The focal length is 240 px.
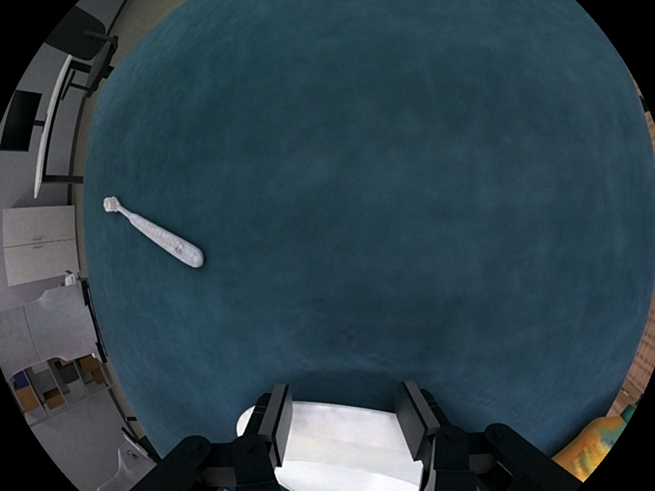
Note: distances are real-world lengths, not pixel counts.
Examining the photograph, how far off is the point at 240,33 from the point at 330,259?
19.3cm

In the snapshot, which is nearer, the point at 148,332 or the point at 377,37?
the point at 377,37

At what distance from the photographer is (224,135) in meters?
0.14

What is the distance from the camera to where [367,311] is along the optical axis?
4.92 inches

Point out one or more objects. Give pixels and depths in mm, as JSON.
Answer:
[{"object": "white toothbrush", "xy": [187, 251], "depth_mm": 152}]

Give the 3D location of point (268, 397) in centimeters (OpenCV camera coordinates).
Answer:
(-2.7, 7.0, 9.2)

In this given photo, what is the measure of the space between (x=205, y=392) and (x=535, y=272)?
0.28 metres

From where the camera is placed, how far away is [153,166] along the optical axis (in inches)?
6.74

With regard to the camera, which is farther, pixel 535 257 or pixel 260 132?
pixel 260 132

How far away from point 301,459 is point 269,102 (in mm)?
227

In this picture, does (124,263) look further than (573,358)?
Yes

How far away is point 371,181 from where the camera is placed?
118 millimetres

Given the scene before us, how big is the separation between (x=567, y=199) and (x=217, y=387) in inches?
11.40

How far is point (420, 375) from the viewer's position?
0.390 ft

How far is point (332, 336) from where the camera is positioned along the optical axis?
0.13 metres

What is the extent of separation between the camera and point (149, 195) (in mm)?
175

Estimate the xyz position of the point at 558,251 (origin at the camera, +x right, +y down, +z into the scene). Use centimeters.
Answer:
(12.6, 0.3, 8.8)

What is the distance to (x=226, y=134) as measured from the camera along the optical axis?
0.14 meters
